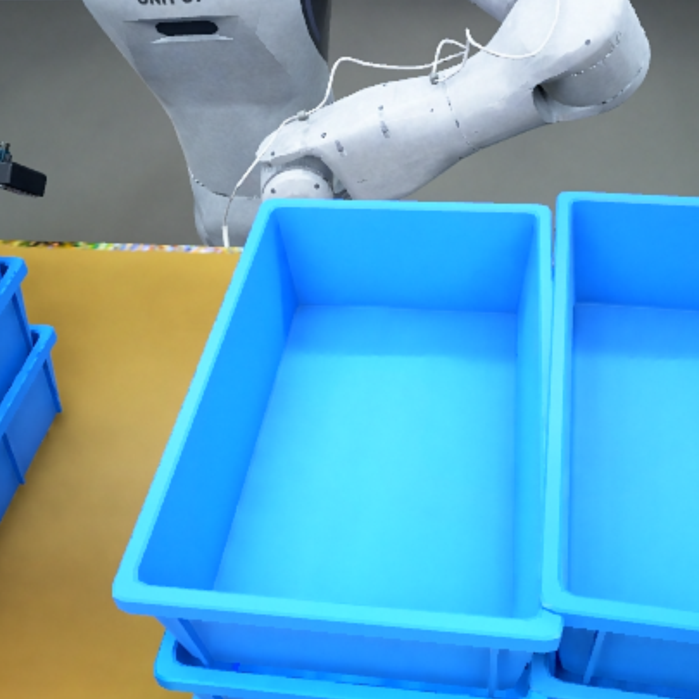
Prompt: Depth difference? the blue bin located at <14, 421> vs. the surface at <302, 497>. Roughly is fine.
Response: about 0.13 m

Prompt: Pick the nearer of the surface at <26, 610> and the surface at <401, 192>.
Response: the surface at <26, 610>

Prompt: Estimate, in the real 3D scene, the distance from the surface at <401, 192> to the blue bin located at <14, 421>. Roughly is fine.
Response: about 0.48 m

